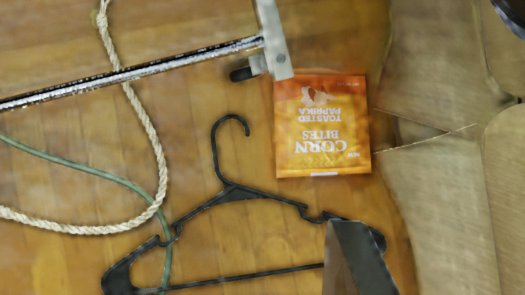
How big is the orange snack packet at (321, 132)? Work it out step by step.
Actual size ~ 14.4 cm
Endpoints: (318, 75), (324, 175)
Apparent size = sqrt((324 - 318)**2 + (175 - 75)**2) = 100 px
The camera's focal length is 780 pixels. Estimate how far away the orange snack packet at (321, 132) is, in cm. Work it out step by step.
Distance = focal length * actual size / apparent size = 780 * 14.4 / 100 = 112.3 cm
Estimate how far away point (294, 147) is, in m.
1.112
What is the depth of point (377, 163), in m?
1.147
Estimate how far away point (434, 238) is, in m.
1.050
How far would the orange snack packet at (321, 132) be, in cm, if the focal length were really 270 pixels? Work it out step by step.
Distance = focal length * actual size / apparent size = 270 * 14.4 / 100 = 38.9 cm
